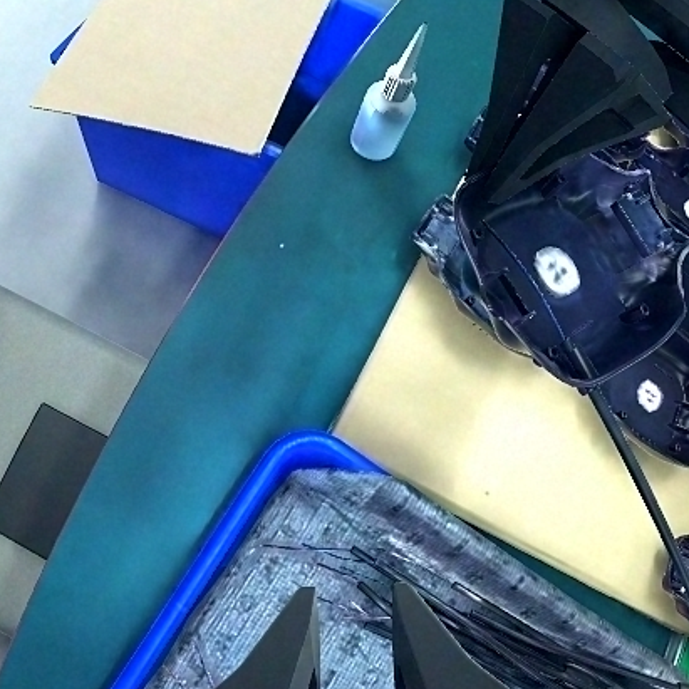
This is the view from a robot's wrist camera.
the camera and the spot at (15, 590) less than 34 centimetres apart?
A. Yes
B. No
B. No

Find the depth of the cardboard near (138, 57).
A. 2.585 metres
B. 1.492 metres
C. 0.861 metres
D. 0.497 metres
C. 0.861 metres

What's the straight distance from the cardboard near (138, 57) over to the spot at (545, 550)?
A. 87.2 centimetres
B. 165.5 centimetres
A. 87.2 centimetres

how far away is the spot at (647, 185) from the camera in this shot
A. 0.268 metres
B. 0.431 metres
A. 0.268 metres

